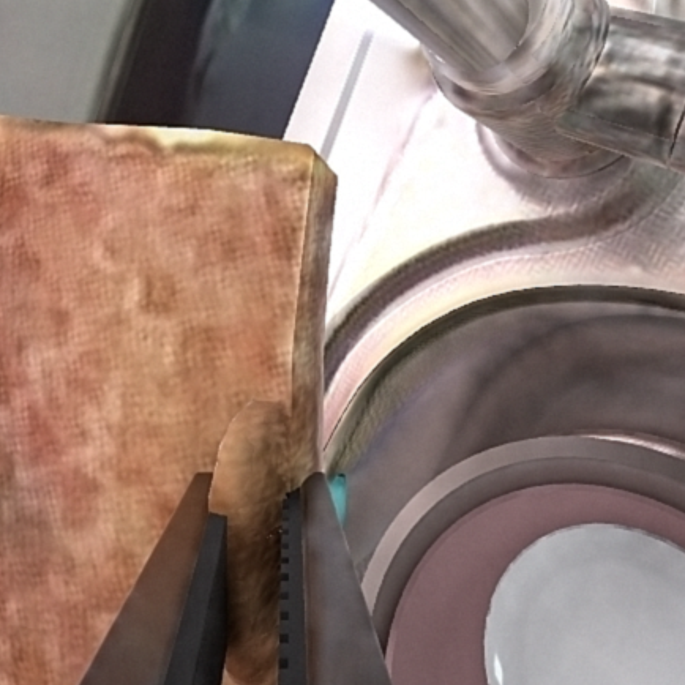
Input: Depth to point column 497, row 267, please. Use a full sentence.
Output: The distance from the camera to point column 497, row 267 is 25.3 cm.
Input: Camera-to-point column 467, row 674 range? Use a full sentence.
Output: Measured from the camera, point column 467, row 674 is 34.5 cm away.
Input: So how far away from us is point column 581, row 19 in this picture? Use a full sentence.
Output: The camera is separated from point column 581, row 19 by 15.2 cm.
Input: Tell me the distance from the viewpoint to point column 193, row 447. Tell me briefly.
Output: The depth of point column 193, row 447 is 12.7 cm.
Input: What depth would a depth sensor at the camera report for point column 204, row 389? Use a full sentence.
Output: Relative to the camera, point column 204, row 389 sits at a depth of 12.6 cm.
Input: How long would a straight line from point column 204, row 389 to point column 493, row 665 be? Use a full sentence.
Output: The distance from point column 204, row 389 to point column 493, row 665 is 26.7 cm.
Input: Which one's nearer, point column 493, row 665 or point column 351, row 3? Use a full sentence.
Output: Of point column 351, row 3 and point column 493, row 665, the one nearer the lens is point column 351, row 3.
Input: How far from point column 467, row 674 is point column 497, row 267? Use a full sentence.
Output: Taking depth into account, point column 497, row 267 and point column 467, row 674 are 20.1 cm apart.
